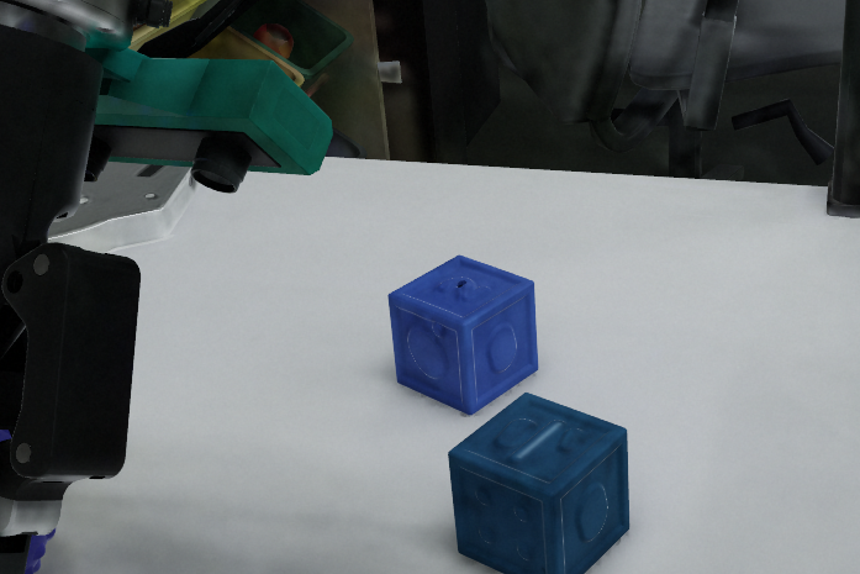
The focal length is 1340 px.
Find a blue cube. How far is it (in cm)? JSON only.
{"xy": [452, 315], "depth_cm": 64.9}
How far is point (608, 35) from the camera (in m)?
1.971
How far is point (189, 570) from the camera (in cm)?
57.2
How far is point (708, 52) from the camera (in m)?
1.913
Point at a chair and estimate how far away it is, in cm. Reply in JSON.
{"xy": [580, 5], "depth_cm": 198.6}
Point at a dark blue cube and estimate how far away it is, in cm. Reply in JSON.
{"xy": [534, 459], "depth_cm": 54.4}
